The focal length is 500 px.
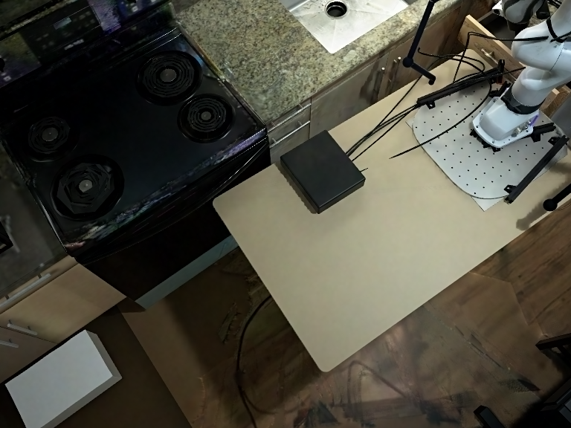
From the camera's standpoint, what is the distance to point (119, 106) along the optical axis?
1.731 metres

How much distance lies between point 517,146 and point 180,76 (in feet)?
4.054

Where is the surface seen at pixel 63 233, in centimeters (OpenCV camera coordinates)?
(-69.5, 6.2, 155.1)

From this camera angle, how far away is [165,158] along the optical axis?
64.99 inches

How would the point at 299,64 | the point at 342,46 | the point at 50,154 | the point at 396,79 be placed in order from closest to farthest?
1. the point at 50,154
2. the point at 299,64
3. the point at 342,46
4. the point at 396,79

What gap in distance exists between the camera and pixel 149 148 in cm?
166.7

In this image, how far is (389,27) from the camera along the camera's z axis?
1913mm

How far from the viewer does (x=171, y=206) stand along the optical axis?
5.511 feet

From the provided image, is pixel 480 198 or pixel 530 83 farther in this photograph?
pixel 480 198

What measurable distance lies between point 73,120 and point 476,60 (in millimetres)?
1505

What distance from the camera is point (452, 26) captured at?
219.4cm

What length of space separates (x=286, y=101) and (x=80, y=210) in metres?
0.796

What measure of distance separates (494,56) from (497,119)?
412mm

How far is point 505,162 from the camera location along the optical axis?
1.763 metres

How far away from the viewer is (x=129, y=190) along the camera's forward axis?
63.29 inches

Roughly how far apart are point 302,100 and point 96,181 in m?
0.767

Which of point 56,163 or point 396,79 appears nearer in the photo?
point 56,163

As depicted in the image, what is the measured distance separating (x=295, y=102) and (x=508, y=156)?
78.7 cm

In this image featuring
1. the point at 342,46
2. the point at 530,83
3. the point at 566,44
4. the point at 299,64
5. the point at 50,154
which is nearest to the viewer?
the point at 566,44

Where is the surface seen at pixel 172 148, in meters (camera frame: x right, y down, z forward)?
(-0.379, -0.221, 1.666)

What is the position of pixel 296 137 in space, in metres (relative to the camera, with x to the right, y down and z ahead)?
(0.045, -0.323, 2.083)

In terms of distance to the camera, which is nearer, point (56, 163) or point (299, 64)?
point (56, 163)

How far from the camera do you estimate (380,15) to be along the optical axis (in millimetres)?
2132
